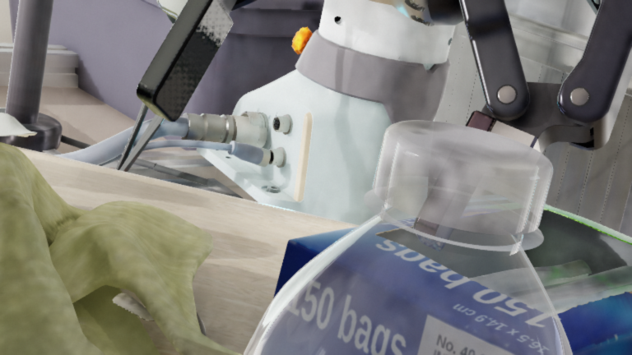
| the surface at 266,67 rearward offset from the surface at 136,163 | 207 millimeters |
| more distant of the surface at 93,94 / the surface at 142,165 | the surface at 93,94 |
| the surface at 464,57 camera depth | 1916 millimeters |
| Distance (the surface at 93,94, the surface at 142,165) | 377 millimeters |
